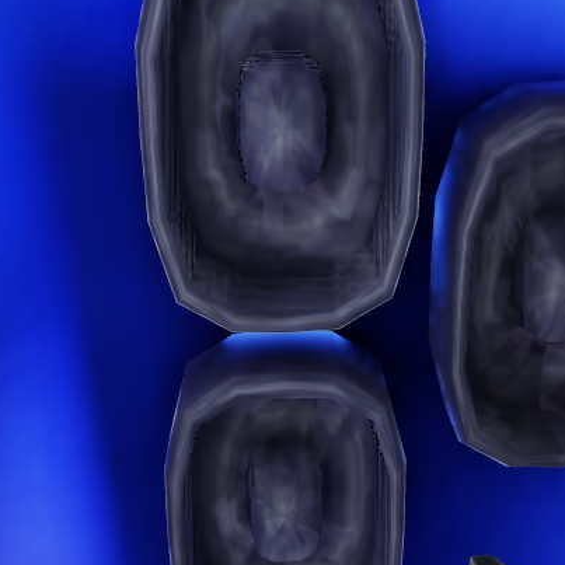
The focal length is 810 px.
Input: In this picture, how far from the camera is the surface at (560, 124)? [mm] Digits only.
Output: 89
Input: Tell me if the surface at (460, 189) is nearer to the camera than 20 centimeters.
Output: yes
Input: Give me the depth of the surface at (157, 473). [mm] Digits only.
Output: 122
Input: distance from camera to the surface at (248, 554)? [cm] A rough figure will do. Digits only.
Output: 12
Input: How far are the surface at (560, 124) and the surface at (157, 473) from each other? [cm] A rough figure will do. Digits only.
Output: 7
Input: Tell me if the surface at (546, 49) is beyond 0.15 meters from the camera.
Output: no
